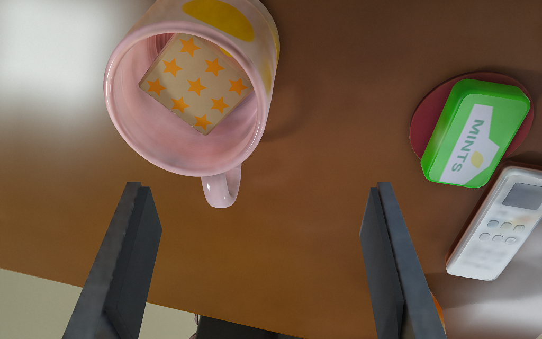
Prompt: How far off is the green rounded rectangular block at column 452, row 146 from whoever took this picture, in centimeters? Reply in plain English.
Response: The camera is separated from the green rounded rectangular block at column 452, row 146 by 32.8 centimeters.

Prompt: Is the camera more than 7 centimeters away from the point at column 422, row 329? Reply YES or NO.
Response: YES

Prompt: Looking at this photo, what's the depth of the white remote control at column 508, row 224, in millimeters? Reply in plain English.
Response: The white remote control at column 508, row 224 appears at a camera distance of 376 millimeters.

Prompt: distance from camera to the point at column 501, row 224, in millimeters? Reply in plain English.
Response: The depth of the point at column 501, row 224 is 377 millimeters.

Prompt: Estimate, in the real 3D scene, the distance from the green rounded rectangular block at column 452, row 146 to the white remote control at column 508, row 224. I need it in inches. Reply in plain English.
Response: The green rounded rectangular block at column 452, row 146 and the white remote control at column 508, row 224 are 4.2 inches apart.

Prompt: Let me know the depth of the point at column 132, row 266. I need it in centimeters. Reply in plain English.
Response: The z-distance from the camera to the point at column 132, row 266 is 11.7 centimeters.

